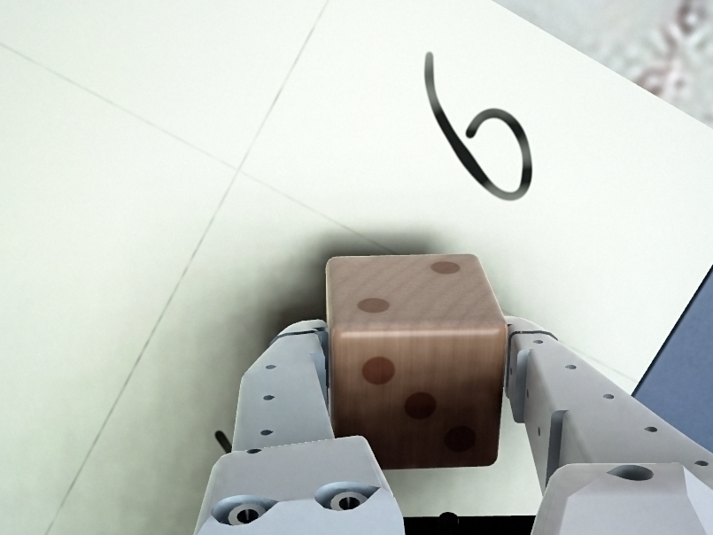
The distance from the camera to the point at (461, 210) exceeds that to the point at (382, 503) by 11.2cm.
Going straight from the point at (696, 289) to the point at (461, 210) covers 5.7cm.
The wooden cube located at (428, 399) lies at roughly 14.8cm from the camera.
Measured from the camera, the point at (696, 289) is 20.1cm away.
The distance from the camera to the point at (364, 376) is 14.6cm.
The point at (432, 422) lies at roughly 15.1cm from the camera.
